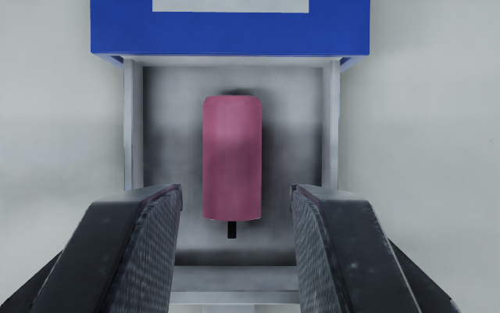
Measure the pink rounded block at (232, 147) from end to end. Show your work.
Real size ≈ 3.2 cm
Edge pixels: (232, 95), (232, 238)
Size in pixels = 238 - 95 = 143 px
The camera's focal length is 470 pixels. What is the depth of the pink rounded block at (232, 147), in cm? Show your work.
Distance from the camera = focal length * real size / size in pixels = 470 * 3.2 / 143 = 10.5 cm
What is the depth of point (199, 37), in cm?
9.1
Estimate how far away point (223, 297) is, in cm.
9.7
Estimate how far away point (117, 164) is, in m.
0.12
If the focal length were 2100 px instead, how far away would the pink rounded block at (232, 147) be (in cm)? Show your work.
Distance from the camera = focal length * real size / size in pixels = 2100 * 3.2 / 143 = 47.0 cm
